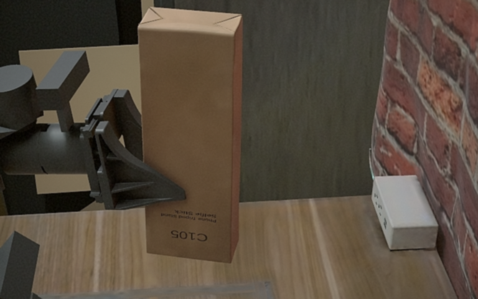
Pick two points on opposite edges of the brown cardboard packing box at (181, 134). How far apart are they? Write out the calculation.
Physical size ≈ 10.5 cm
Edge pixels: (141, 134), (240, 135)
Size in pixels = √((240 - 141)² + (135 - 134)²) = 99 px
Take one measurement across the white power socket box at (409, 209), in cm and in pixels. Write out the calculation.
Physical size ≈ 8.2 cm
Edge pixels: (379, 221), (428, 203)
Size in pixels = √((428 - 379)² + (221 - 203)²) = 52 px
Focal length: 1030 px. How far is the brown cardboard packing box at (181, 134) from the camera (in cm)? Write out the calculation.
Distance = focal length · physical size / size in pixels = 1030 · 10.5 / 99 = 109.2 cm
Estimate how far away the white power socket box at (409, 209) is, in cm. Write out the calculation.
Distance = focal length · physical size / size in pixels = 1030 · 8.2 / 52 = 162.4 cm
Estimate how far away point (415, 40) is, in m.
1.613
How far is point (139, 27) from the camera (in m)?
1.026
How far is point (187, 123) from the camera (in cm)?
107.1
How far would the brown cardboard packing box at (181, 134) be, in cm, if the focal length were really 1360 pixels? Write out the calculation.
Distance = focal length · physical size / size in pixels = 1360 · 10.5 / 99 = 144.2 cm
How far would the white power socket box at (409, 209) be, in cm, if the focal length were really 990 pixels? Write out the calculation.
Distance = focal length · physical size / size in pixels = 990 · 8.2 / 52 = 156.1 cm
